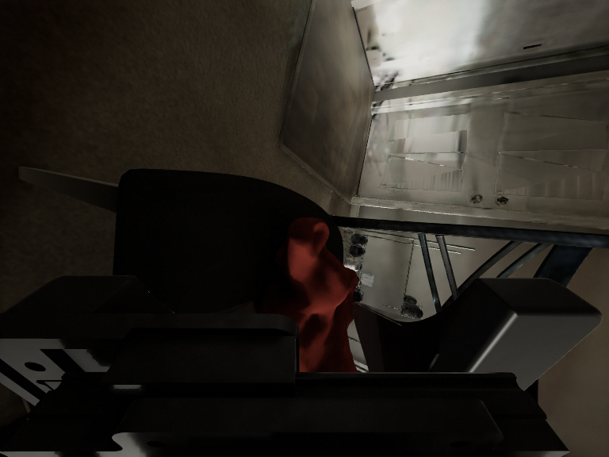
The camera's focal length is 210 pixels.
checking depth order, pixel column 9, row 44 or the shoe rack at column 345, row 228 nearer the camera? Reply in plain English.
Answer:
Of the two, pixel column 9, row 44 and the shoe rack at column 345, row 228, the one nearest the camera is pixel column 9, row 44.
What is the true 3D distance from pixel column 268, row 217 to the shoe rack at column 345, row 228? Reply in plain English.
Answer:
distance from pixel column 268, row 217 to the shoe rack at column 345, row 228 is roughly 135.9 cm
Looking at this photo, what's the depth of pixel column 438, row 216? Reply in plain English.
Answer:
Pixel column 438, row 216 has a depth from the camera of 171.9 cm.
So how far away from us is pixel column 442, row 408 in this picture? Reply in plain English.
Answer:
The camera is separated from pixel column 442, row 408 by 2.7 cm.
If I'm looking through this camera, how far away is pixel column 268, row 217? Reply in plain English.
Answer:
Pixel column 268, row 217 has a depth from the camera of 23.9 cm.
